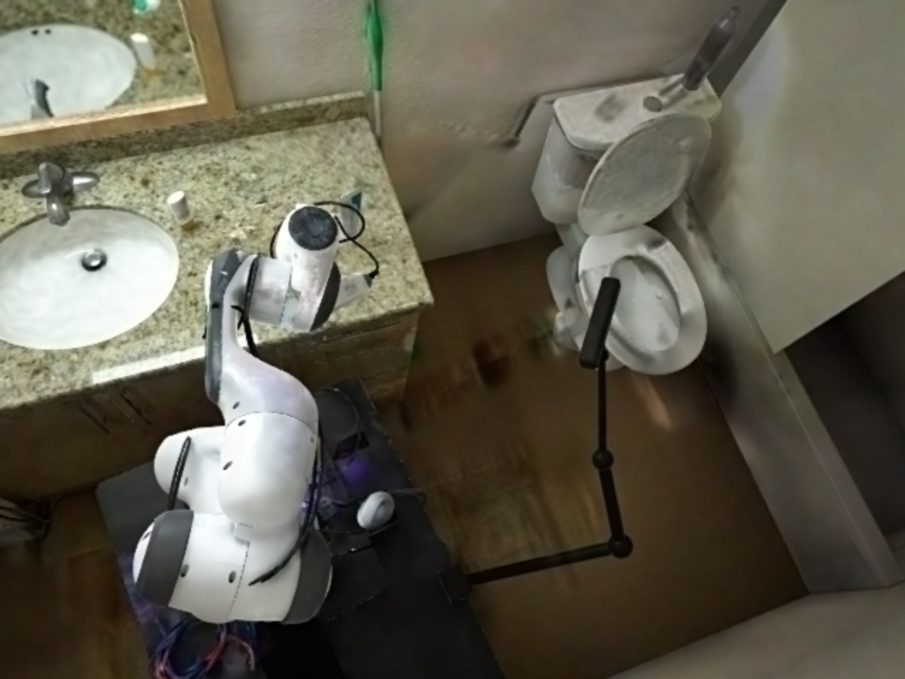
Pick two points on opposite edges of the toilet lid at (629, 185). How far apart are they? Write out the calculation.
True size ≈ 50.1 cm
Endpoints: (584, 231), (701, 114)
Size in pixels = √((701 - 584)² + (231 - 114)²) = 165 px
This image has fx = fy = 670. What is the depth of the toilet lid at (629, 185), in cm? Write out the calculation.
Distance from the camera = focal length × true size / size in pixels = 670 × 50.1 / 165 = 203.4 cm
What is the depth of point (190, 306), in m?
1.469
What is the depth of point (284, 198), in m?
1.606
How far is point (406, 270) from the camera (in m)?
1.575
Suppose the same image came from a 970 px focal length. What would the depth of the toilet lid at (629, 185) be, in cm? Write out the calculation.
Distance from the camera = focal length × true size / size in pixels = 970 × 50.1 / 165 = 294.5 cm
